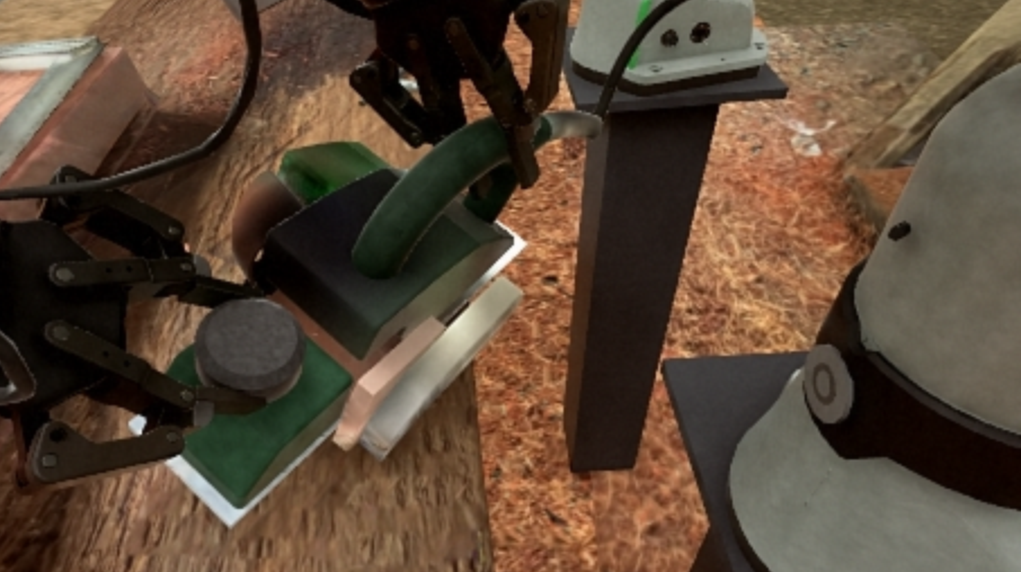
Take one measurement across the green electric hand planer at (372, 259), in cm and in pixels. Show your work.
Physical span ≈ 27.5 cm
Edge pixels: (177, 474), (498, 121)
Apparent span = √((498 − 177)² + (474 − 121)²) = 477 px
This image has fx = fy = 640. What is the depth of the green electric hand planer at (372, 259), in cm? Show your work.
Distance = focal length × physical span ÷ apparent span = 640 × 27.5 ÷ 477 = 36.9 cm
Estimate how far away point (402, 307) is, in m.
0.36
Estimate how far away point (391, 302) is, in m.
0.35
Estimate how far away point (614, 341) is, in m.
1.06
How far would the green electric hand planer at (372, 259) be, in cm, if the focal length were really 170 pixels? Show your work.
Distance = focal length × physical span ÷ apparent span = 170 × 27.5 ÷ 477 = 9.8 cm
